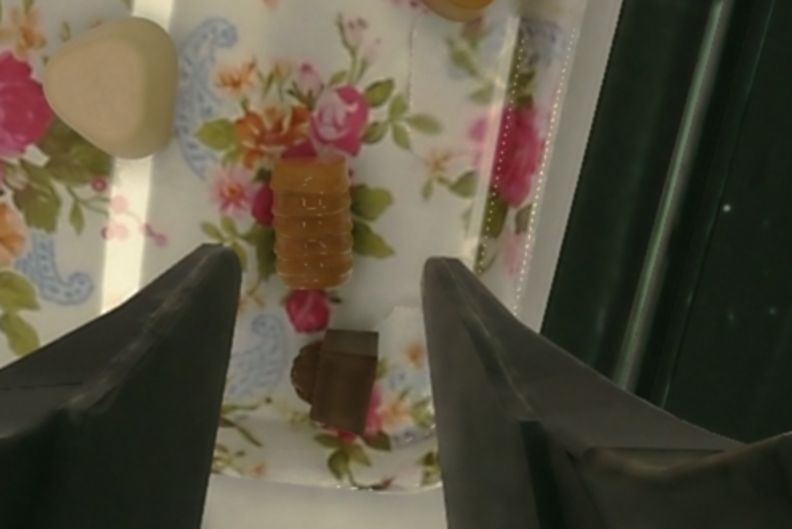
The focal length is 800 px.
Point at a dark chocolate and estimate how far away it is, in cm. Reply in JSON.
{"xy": [339, 398], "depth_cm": 19.5}
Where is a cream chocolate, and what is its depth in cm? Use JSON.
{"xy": [104, 91], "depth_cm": 18.0}
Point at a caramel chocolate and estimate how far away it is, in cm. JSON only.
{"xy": [324, 245], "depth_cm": 19.1}
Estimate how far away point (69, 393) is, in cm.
8.2
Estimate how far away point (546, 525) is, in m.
0.072
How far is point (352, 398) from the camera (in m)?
0.194
